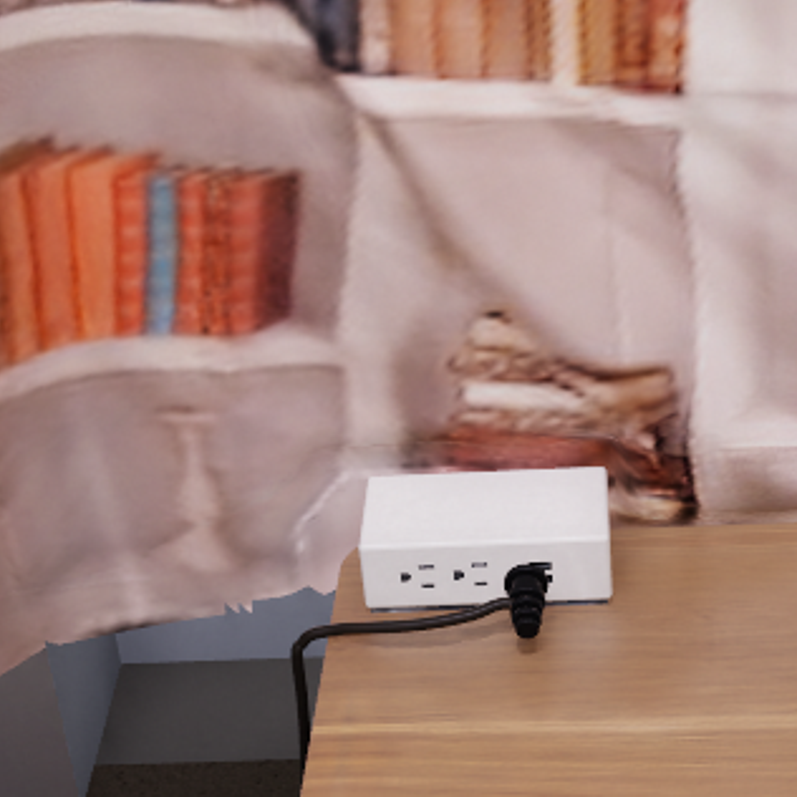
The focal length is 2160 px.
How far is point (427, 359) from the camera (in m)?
1.22
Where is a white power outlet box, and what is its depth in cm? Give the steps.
Pixel: (503, 520)
Opposite edges: (358, 545), (609, 535)
Apparent size = √((609 - 358)² + (545 - 535)²) = 251 px
Real size ≈ 13.9 cm
Distance = focal length × real size / apparent size = 2160 × 13.9 / 251 = 119.6 cm
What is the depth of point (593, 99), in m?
1.13
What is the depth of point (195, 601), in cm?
128.4
